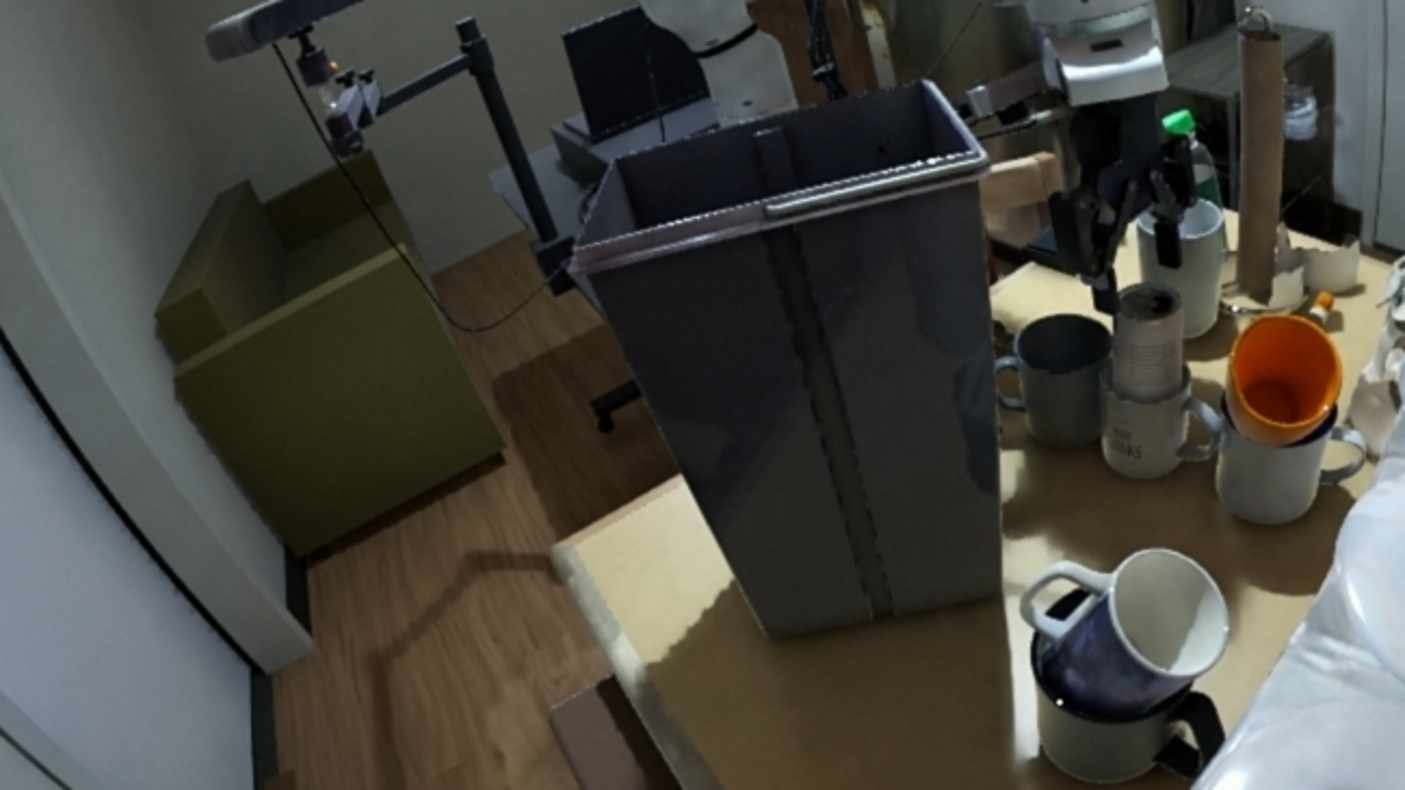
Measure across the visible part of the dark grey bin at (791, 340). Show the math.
True size ≈ 20.2 cm
Opposite edges: (649, 408), (993, 328)
Size in the image = √((993 − 649)² + (408 − 328)²) = 353 px
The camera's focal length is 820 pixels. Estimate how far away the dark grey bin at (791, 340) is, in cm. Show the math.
Distance = focal length × true size ÷ size in the image = 820 × 20.2 ÷ 353 = 46.9 cm
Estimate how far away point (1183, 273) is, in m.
0.712
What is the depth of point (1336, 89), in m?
1.854
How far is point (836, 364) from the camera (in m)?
0.459
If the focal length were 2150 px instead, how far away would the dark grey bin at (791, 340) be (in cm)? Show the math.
Distance = focal length × true size ÷ size in the image = 2150 × 20.2 ÷ 353 = 123.0 cm
